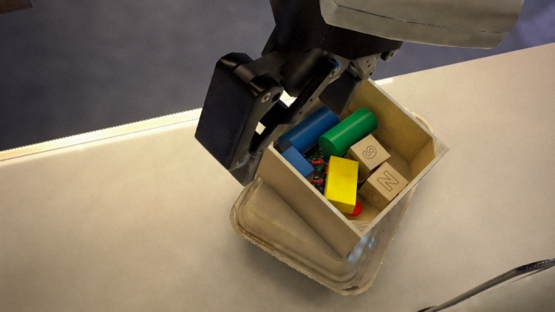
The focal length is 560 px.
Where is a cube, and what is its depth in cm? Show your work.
Location: (386, 177)
Edge pixels: (368, 201), (396, 172)
Size in pixels = √((396 − 368)² + (201 − 172)²) = 40 px
True size ≈ 4.0 cm
Depth = focal length × true size / size in pixels = 560 × 4.0 / 40 = 56.0 cm
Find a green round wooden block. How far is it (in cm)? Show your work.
Location: (337, 136)
Edge pixels: (322, 152), (373, 115)
Size in pixels = √((373 − 322)² + (152 − 115)²) = 63 px
True size ≈ 6.2 cm
Depth = focal length × true size / size in pixels = 560 × 6.2 / 63 = 55.1 cm
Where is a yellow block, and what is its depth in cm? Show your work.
Location: (340, 175)
Edge pixels: (326, 182), (356, 186)
Size in pixels = √((356 − 326)² + (186 − 182)²) = 30 px
True size ≈ 2.9 cm
Depth = focal length × true size / size in pixels = 560 × 2.9 / 30 = 54.1 cm
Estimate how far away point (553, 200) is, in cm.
67.8
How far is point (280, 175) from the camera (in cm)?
50.4
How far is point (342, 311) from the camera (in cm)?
57.2
